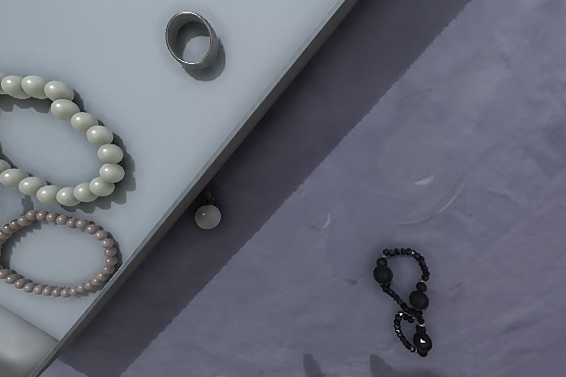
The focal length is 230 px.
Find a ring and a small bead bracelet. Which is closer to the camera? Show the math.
Ring: pixel (182, 19), depth ≈ 10.5 cm
Small bead bracelet: pixel (15, 279), depth ≈ 13.7 cm
Depths: 10.5 < 13.7
Closer: ring
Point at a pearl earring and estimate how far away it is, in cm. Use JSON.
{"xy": [204, 213], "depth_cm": 12.1}
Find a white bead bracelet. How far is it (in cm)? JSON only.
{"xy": [82, 122], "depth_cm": 11.1}
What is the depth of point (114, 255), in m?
0.14
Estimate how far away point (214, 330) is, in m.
0.15
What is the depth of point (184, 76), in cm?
11.4
